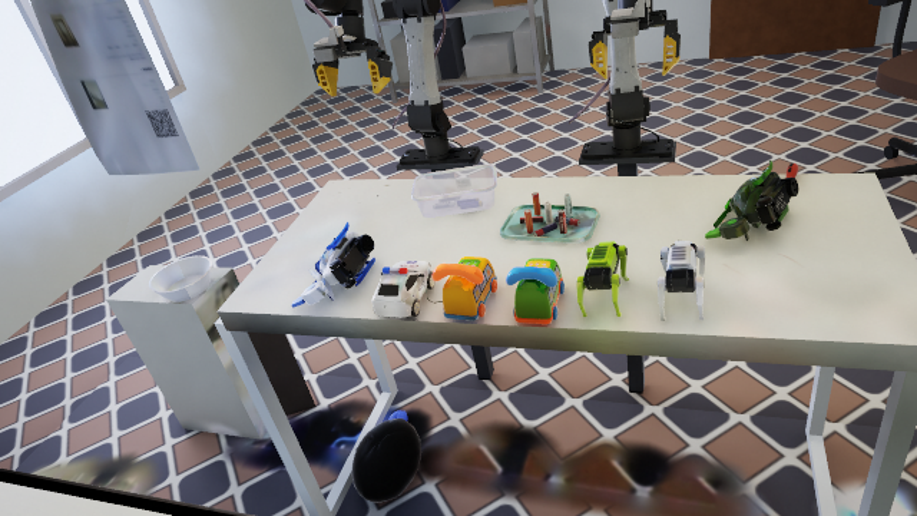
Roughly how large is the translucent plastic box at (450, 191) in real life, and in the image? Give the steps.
True size ~ 18.0 cm
Edge pixels: (412, 197), (497, 185)
Apparent size = sqrt((497 - 412)**2 + (197 - 185)**2) = 86 px
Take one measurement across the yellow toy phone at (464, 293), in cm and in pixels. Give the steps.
True size ~ 11.3 cm
Edge pixels: (464, 256), (464, 319)
Apparent size = 319 - 256 = 63 px
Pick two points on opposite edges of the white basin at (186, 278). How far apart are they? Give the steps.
True size ~ 16.0 cm
Edge pixels: (154, 291), (211, 268)
Apparent size = sqrt((211 - 154)**2 + (291 - 268)**2) = 61 px
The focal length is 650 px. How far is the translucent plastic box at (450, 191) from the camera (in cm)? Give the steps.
Depth = focal length * true size / apparent size = 650 * 18.0 / 86 = 136.0 cm
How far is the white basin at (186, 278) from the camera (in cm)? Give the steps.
Depth = focal length * true size / apparent size = 650 * 16.0 / 61 = 170.5 cm
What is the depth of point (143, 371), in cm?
238.0
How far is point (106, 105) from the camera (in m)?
1.041
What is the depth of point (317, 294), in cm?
116.1
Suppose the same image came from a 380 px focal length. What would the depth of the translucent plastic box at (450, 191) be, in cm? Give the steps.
Depth = focal length * true size / apparent size = 380 * 18.0 / 86 = 79.5 cm
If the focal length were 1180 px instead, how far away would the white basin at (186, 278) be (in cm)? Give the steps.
Depth = focal length * true size / apparent size = 1180 * 16.0 / 61 = 309.5 cm
